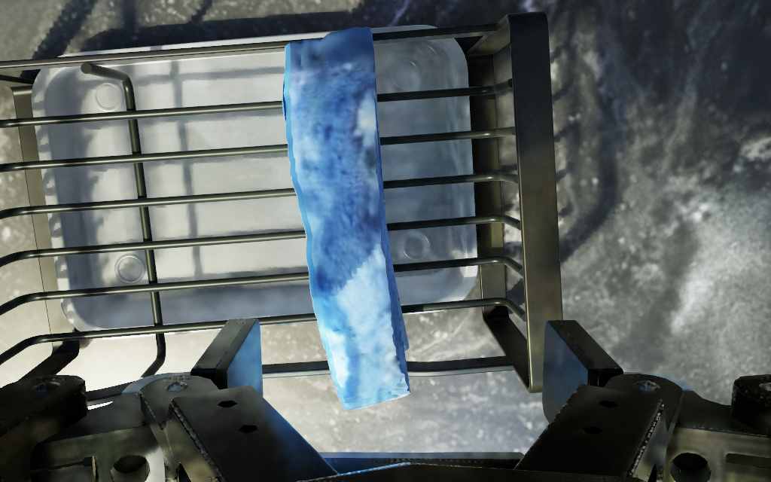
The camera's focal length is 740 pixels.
For the fingertips to be even with the black sponge holder seen at (538, 141), the arm must advance 3.9 cm.
For a straight-on approach to the blue cloth seen at (368, 298), shift the end effector 0.9 cm to the left and 0.6 cm up.
Distance from the claw tips to pixel (524, 277) is estimated at 5.3 cm.
Your fingertips get to pixel (535, 145) if you move the hand 3.8 cm to the right, 4.7 cm up and 3.9 cm forward.
